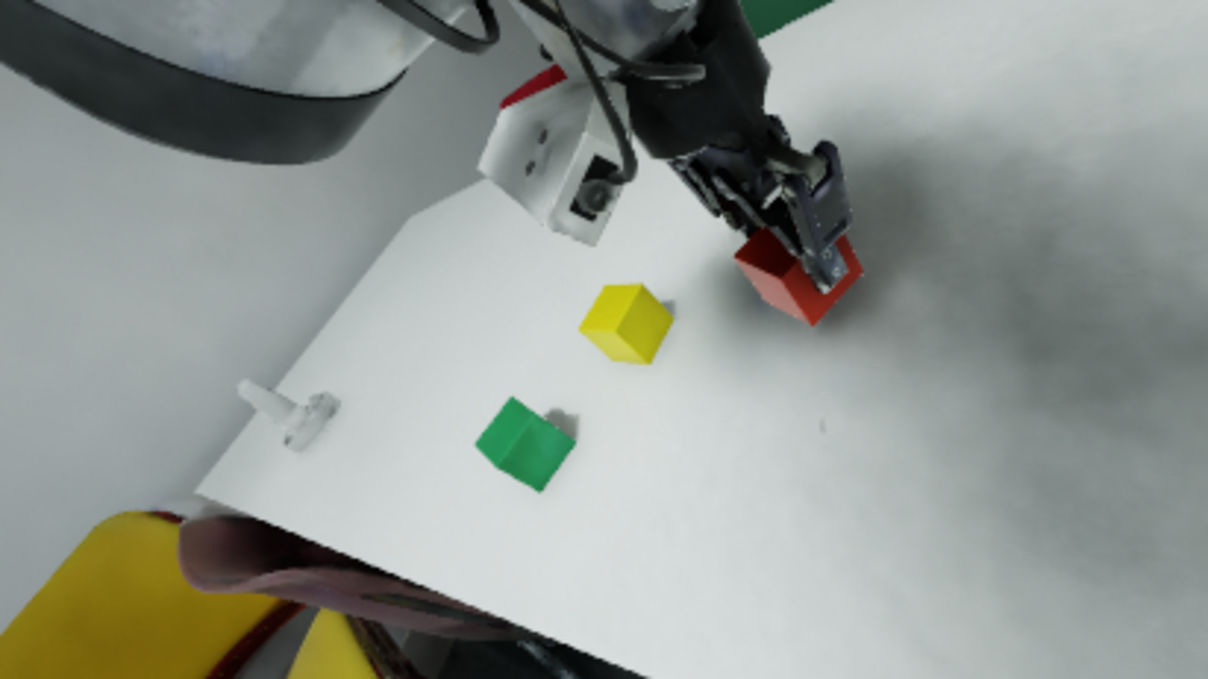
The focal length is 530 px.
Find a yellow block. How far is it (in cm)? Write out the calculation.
Location: (630, 321)
Edges: (594, 300), (660, 342)
Size in the image = √((660 - 594)² + (342 - 300)²) = 78 px
True size ≈ 6.7 cm
Depth = focal length · true size / size in the image = 530 · 6.7 / 78 = 45.5 cm
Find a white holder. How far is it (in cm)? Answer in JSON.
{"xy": [260, 398], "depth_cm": 75.4}
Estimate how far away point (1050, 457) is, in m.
0.24
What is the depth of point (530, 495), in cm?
42.9
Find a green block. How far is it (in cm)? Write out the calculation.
Location: (521, 451)
Edges: (490, 422), (557, 469)
Size in the image = √((557 - 490)² + (469 - 422)²) = 82 px
True size ≈ 6.7 cm
Depth = focal length · true size / size in the image = 530 · 6.7 / 82 = 43.3 cm
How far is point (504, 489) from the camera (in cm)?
45.4
